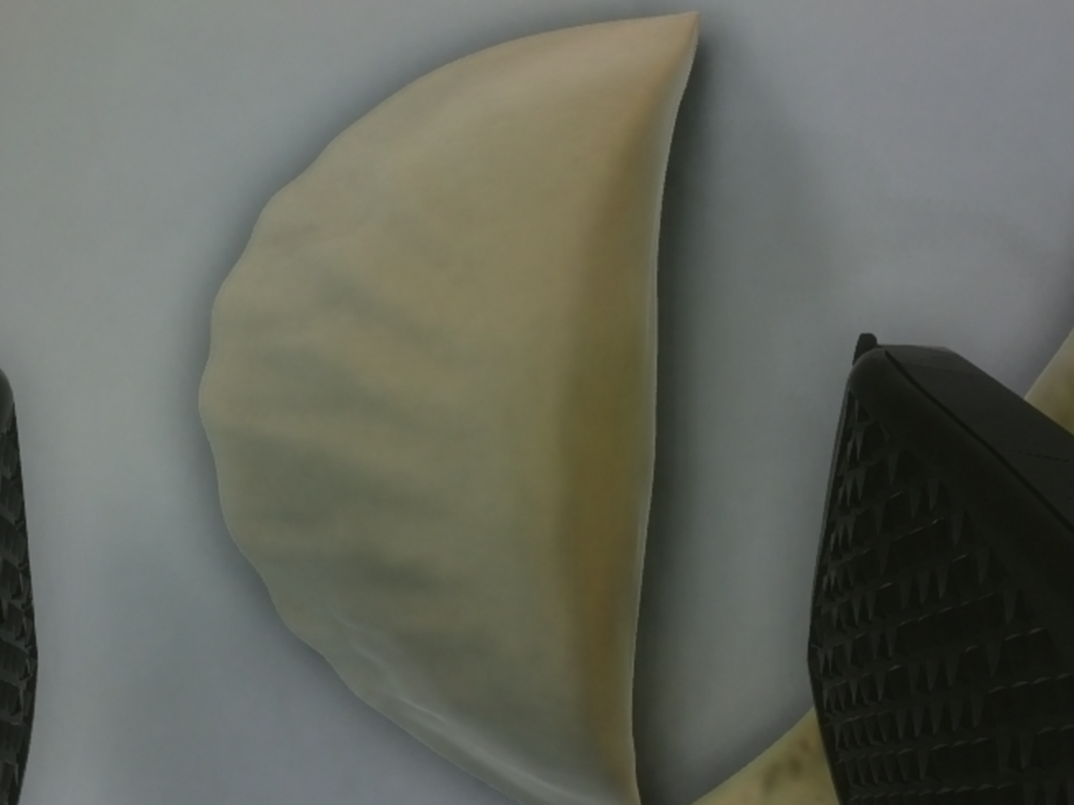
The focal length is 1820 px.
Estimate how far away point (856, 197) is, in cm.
13.1
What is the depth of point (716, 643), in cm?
13.5
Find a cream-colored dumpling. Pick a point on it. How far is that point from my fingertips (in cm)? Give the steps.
Where the fingertips would meet: pixel (411, 481), depth: about 11.2 cm
Cream-colored dumpling: pixel (509, 306), depth: about 10.9 cm
Ahead = object depth - fingertip depth = 10.9 - 11.2 = -0.3 cm
Right of the fingertips: about 0.6 cm
Down from the fingertips: about -1.1 cm
Distance = sqrt(ahead^2 + right^2 + down^2) = sqrt((-0.3)^2 + 0.6^2 + (-1.1)^2) = 1.3 cm
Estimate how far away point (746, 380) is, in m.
0.133
